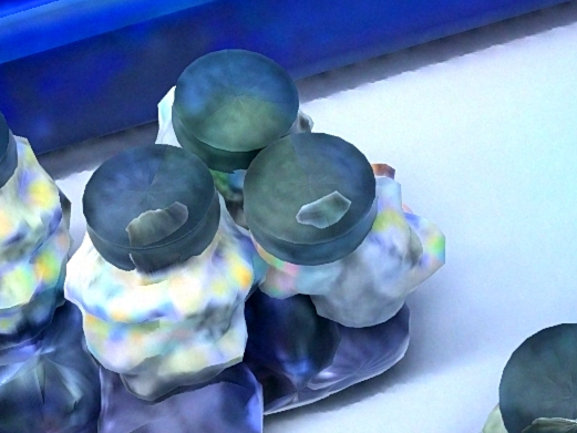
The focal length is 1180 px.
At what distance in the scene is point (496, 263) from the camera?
0.307 m

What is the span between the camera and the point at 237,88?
0.258m

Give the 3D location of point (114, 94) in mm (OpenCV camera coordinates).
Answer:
(-48, -34, 323)

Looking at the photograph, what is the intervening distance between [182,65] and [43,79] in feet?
0.125

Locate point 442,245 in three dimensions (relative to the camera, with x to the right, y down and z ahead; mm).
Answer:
(34, 6, 262)

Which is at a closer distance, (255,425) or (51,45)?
(255,425)

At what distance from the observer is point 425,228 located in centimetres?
26.0

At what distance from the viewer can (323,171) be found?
24.4cm

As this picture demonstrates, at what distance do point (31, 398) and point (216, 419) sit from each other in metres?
0.042

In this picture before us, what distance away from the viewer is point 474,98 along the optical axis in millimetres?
339

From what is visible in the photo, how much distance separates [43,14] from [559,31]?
0.157 meters

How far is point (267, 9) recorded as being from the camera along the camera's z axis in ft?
1.044

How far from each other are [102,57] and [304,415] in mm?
108

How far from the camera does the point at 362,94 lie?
0.342 meters

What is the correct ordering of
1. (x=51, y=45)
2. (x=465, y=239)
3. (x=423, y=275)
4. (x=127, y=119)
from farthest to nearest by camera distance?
(x=127, y=119)
(x=465, y=239)
(x=51, y=45)
(x=423, y=275)

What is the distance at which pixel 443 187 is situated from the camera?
0.321 m

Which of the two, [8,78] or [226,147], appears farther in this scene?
[8,78]
